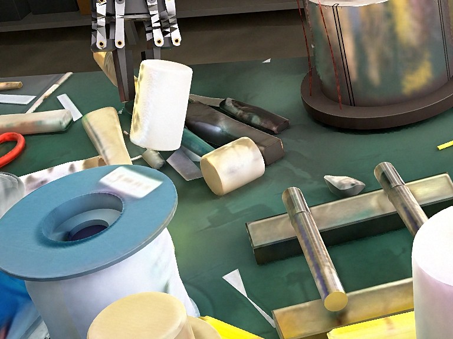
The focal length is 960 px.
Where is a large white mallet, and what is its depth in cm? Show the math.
Location: (157, 105)
Edges: (151, 149), (165, 60)
Span in pixels = √((165 - 151)² + (149 - 60)²) = 90 px
Physical span ≈ 9.2 cm
Depth = focal length × physical span / span in pixels = 960 × 9.2 / 90 = 98.1 cm
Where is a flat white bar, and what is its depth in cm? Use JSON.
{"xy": [12, 121], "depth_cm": 126.7}
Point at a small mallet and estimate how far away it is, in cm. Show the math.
Location: (231, 157)
Edges: (199, 165), (242, 137)
Span in pixels = √((242 - 199)² + (165 - 137)²) = 51 px
Physical span ≈ 5.5 cm
Depth = focal length × physical span / span in pixels = 960 × 5.5 / 51 = 103.5 cm
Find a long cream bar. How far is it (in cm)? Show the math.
Location: (98, 121)
Edges: (92, 143), (122, 134)
Span in pixels = √((122 - 92)² + (143 - 134)²) = 31 px
Physical span ≈ 3.8 cm
Depth = focal length × physical span / span in pixels = 960 × 3.8 / 31 = 117.7 cm
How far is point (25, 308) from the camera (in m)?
0.887
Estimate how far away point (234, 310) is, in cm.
85.7
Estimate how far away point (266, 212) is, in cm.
98.0
